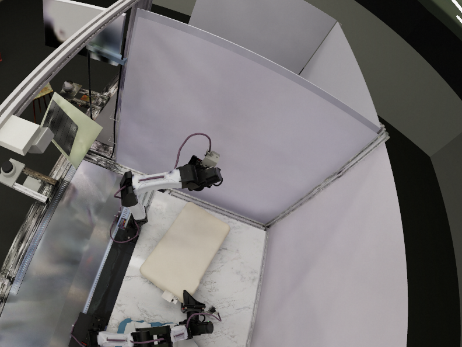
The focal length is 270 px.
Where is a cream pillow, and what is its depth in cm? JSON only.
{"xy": [171, 254], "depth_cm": 128.4}
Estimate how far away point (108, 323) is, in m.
1.106
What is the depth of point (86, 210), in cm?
133.4
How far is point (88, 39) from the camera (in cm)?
53.5
